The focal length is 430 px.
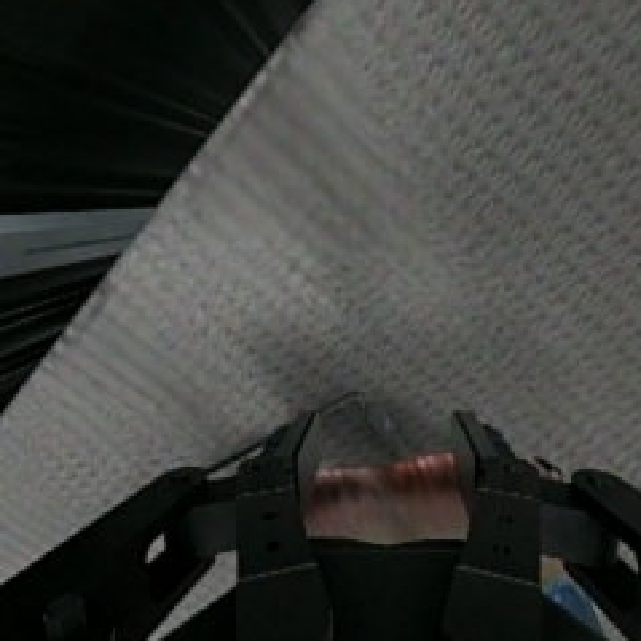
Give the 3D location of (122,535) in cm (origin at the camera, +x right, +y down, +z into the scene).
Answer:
(-3.7, 4.7, 8.5)

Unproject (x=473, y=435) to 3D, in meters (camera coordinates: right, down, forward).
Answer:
(0.048, 0.041, 0.120)

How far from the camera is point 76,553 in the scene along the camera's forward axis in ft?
0.264

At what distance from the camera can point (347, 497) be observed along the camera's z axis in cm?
14.4

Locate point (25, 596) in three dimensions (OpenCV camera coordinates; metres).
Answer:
(-0.046, 0.049, 0.071)

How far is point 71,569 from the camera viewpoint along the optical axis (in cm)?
7.6

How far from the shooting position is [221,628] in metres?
0.061

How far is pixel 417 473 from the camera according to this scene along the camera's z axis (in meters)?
0.140

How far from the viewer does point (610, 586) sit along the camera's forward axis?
3.19 inches

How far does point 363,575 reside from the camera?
0.069 metres

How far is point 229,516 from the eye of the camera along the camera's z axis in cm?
10.3

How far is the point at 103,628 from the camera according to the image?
0.071m
